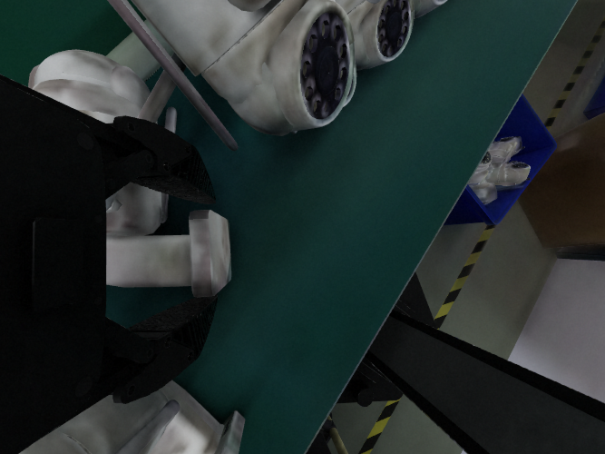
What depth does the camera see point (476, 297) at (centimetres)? 119.3 centimetres
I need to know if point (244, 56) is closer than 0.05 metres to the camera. no
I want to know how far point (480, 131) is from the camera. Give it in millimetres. 343 millimetres
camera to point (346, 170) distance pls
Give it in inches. 11.3 inches
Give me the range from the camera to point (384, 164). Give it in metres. 0.301 metres
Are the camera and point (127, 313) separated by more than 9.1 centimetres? yes
